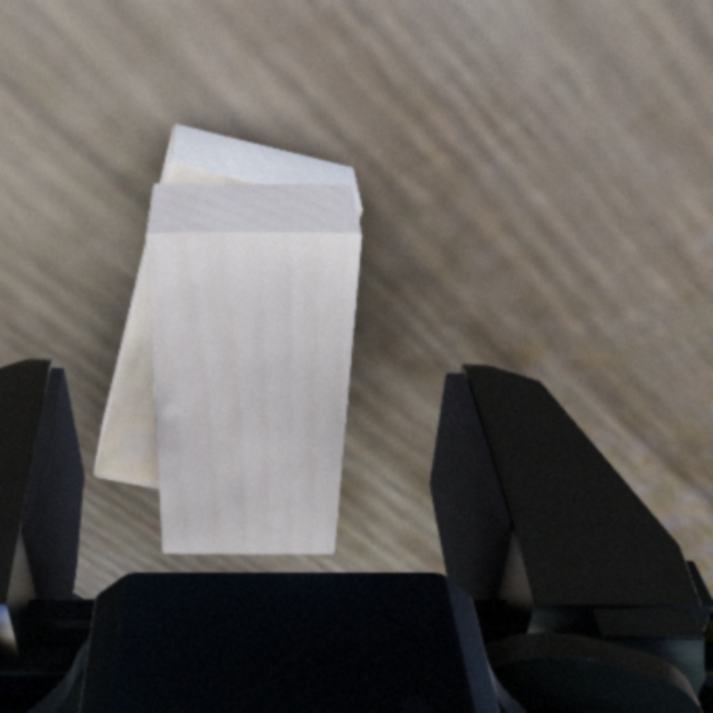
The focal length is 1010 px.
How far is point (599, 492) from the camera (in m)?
0.115
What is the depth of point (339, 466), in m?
0.155
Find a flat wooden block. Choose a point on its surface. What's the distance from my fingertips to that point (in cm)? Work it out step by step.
Where the fingertips would meet: pixel (259, 424), depth ≈ 14.6 cm
Flat wooden block: pixel (238, 458), depth ≈ 15.4 cm
Forward = object depth - fingertip depth = 15.4 - 14.6 = 0.8 cm
Right of the fingertips ≈ -0.3 cm
Down from the fingertips ≈ 0.6 cm
Distance = √(forward² + right² + down²) = √(0.8² + (-0.3)² + 0.6²) = 1.0 cm
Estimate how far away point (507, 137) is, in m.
0.157
